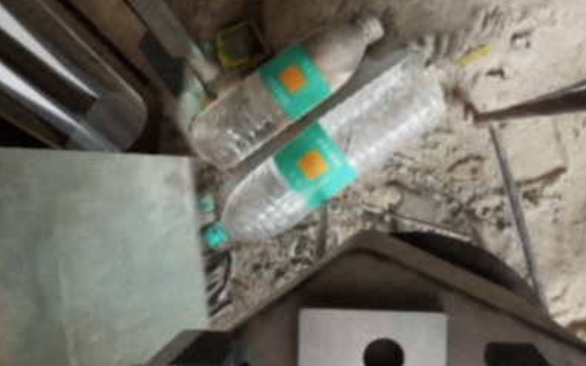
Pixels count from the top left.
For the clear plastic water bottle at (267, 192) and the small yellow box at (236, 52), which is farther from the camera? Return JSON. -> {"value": "small yellow box"}
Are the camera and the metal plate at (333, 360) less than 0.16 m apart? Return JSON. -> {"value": true}
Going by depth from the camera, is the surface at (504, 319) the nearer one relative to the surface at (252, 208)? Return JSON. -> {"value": true}
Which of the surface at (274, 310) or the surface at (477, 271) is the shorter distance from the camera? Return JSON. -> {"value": "surface at (274, 310)"}
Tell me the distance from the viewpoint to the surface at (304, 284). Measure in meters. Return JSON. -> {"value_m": 0.10}
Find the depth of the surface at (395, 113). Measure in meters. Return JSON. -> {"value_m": 0.38}
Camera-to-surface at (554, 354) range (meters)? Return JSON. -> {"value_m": 0.07}
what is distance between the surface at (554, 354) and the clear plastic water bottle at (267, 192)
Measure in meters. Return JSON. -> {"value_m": 0.34}
